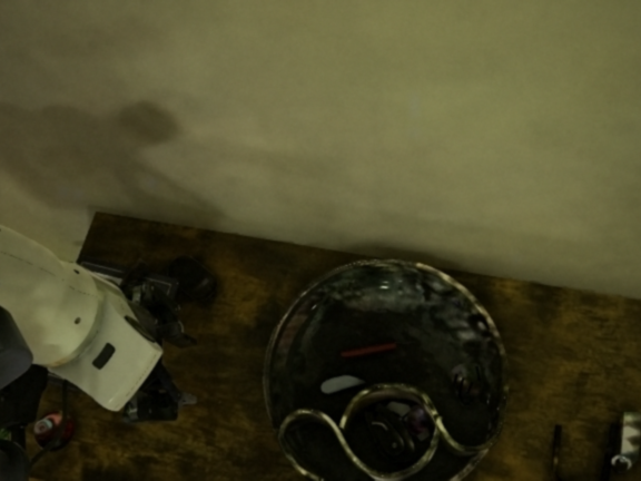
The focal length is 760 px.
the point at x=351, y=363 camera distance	0.90m.
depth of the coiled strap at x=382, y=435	0.85m.
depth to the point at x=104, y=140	0.86m.
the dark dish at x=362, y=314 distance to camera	0.92m.
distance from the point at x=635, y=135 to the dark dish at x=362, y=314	0.40m.
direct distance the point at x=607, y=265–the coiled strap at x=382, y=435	0.32m.
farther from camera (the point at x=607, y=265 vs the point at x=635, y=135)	The point at x=607, y=265.
